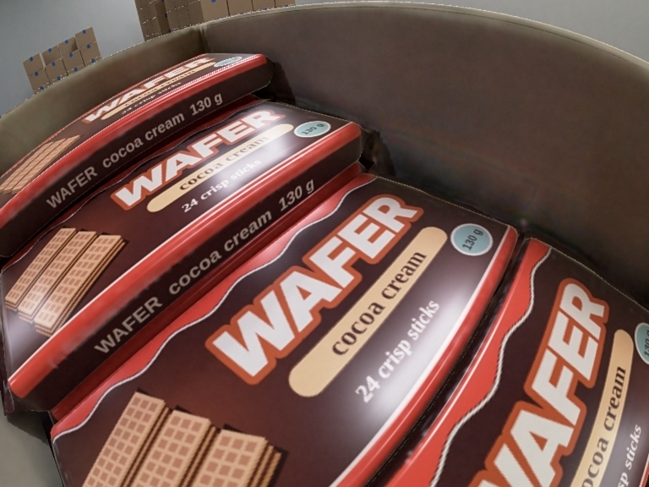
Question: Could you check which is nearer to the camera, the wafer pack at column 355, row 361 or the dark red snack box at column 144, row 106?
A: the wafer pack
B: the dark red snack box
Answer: A: the wafer pack

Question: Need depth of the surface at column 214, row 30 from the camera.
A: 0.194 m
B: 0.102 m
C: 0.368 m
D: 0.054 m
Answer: A: 0.194 m

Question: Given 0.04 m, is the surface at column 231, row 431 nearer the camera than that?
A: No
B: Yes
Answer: A: No

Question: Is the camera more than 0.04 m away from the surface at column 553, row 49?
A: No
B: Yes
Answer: B: Yes

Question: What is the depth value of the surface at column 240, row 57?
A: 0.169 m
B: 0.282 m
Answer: A: 0.169 m

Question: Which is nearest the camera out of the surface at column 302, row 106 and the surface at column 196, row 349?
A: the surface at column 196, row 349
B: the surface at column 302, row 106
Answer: A: the surface at column 196, row 349

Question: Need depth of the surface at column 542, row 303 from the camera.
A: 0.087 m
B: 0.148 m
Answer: A: 0.087 m

